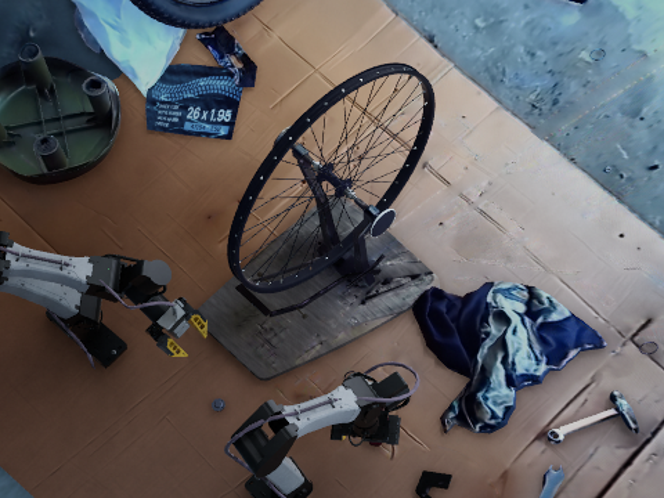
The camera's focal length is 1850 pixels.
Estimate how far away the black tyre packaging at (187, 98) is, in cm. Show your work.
Real size: about 22.5 cm
Edges: (146, 94), (239, 105)
Size in pixels = sqrt((239 - 146)^2 + (105 - 94)^2) = 94 px
Depth = focal length * real size / size in pixels = 1850 * 22.5 / 94 = 442.8 cm
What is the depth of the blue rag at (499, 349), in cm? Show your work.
Real size: about 33.2 cm
Edges: (444, 364), (590, 327)
Size in pixels = sqrt((590 - 444)^2 + (364 - 327)^2) = 151 px
Depth = focal length * real size / size in pixels = 1850 * 33.2 / 151 = 406.8 cm
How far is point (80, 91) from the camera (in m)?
4.427
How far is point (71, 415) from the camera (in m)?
4.047
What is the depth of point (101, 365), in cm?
410.0
